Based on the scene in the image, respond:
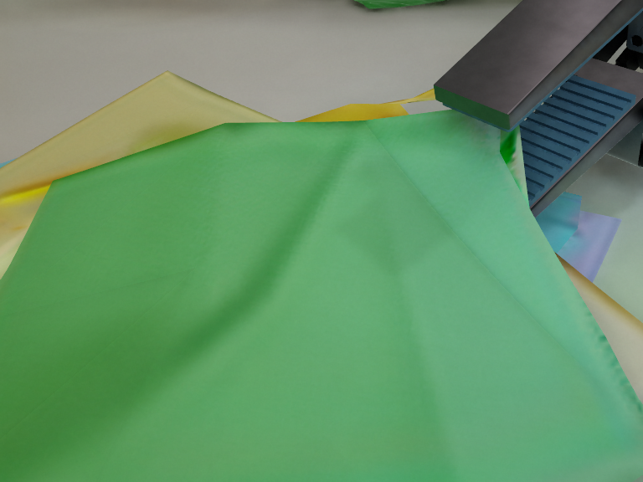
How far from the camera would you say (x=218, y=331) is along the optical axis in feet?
0.481

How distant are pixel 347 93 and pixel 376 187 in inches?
6.71

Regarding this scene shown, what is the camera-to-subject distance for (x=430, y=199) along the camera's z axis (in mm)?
178

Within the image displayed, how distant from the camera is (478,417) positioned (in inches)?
4.92

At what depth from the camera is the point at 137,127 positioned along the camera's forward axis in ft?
0.815

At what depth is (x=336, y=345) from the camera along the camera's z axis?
5.62 inches

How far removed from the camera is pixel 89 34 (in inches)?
19.29

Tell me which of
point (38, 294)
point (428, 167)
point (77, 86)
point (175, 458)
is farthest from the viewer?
point (77, 86)

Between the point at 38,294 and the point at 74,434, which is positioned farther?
the point at 38,294

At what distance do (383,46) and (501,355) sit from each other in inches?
12.84

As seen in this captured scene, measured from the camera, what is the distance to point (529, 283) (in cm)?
15.1

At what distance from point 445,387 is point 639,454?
0.037 meters

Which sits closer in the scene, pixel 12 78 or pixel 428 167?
pixel 428 167

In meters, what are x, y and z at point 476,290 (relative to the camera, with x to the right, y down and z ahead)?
(0.038, 0.012, 0.153)

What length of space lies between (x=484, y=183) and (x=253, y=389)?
8.4 centimetres

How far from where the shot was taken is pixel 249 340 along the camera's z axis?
0.145m

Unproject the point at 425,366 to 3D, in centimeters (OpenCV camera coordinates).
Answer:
(2.3, 2.7, 13.7)

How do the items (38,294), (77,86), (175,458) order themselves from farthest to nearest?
(77,86), (38,294), (175,458)

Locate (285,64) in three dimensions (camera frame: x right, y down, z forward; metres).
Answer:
(-0.023, -0.110, 0.395)

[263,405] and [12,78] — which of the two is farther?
[12,78]

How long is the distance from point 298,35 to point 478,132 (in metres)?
0.310

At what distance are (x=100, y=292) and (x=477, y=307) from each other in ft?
0.301

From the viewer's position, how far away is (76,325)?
0.480ft
